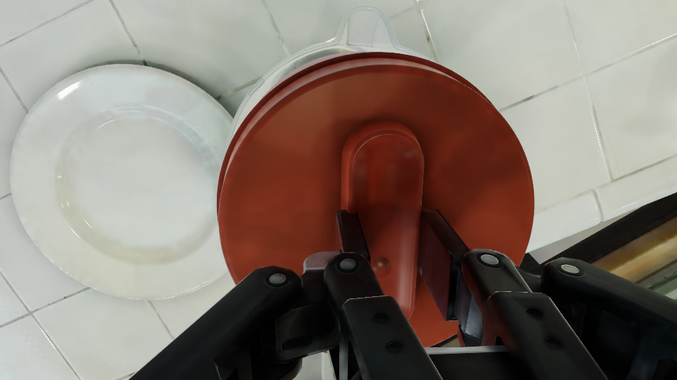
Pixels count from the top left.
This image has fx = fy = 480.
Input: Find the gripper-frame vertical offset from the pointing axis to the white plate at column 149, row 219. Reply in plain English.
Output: The up/down move of the end effector in its own frame that lines it up with the white plate at column 149, row 219 is 10.0 centimeters down.
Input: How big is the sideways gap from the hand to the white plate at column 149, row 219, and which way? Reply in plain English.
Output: To be in line with the white plate at column 149, row 219, the fingertips should slide 16.0 centimeters left.
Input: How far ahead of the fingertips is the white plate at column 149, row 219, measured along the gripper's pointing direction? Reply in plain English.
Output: The forward offset of the white plate at column 149, row 219 from the gripper's fingertips along the tool axis is 25.2 centimeters.
